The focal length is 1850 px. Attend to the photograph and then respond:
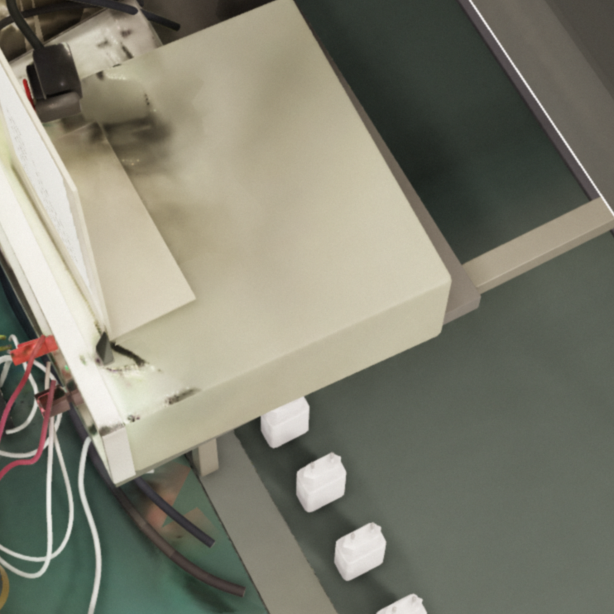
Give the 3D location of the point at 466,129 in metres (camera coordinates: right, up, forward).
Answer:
(0.154, 0.171, 1.789)

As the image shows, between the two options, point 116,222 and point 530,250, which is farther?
point 530,250

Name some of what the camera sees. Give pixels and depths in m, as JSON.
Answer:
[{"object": "black box", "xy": [46, 79], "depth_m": 1.454}, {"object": "flat angled panel", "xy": [89, 213], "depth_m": 1.461}, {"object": "white plastic block", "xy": [326, 482], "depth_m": 1.586}]

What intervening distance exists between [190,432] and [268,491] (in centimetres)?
19.0

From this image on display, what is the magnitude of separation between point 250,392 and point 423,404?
26.6 centimetres

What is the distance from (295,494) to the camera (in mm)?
1639

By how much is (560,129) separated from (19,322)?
1259 millimetres

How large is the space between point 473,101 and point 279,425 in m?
0.41

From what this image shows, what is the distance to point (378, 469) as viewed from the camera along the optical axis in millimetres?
1649

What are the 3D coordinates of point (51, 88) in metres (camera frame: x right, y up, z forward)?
(-0.200, 0.171, 1.451)

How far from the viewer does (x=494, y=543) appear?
1.62 metres

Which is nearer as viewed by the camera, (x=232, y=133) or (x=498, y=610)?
(x=232, y=133)

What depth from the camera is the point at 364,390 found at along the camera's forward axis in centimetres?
167.9

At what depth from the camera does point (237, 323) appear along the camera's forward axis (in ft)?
4.69

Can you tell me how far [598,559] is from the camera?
1618mm

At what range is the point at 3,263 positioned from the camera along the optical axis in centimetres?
157.2

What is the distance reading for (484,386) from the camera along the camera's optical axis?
5.519ft

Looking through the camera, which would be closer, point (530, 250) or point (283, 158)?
point (283, 158)
